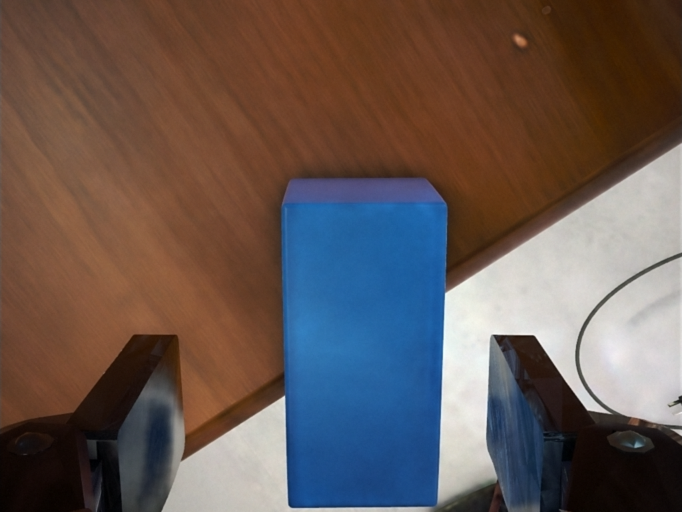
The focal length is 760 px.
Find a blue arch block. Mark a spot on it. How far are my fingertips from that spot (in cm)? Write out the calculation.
Where the fingertips would meet: pixel (336, 380), depth ≈ 13.4 cm
Blue arch block: pixel (344, 313), depth ≈ 13.7 cm
Forward = object depth - fingertip depth = 13.7 - 13.4 = 0.3 cm
Right of the fingertips ≈ 0.1 cm
Down from the fingertips ≈ -1.1 cm
Total distance = sqrt(forward^2 + right^2 + down^2) = sqrt(0.3^2 + 0.1^2 + (-1.1)^2) = 1.1 cm
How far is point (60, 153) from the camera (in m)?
0.160
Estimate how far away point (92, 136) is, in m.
0.159
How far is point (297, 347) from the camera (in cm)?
13.8
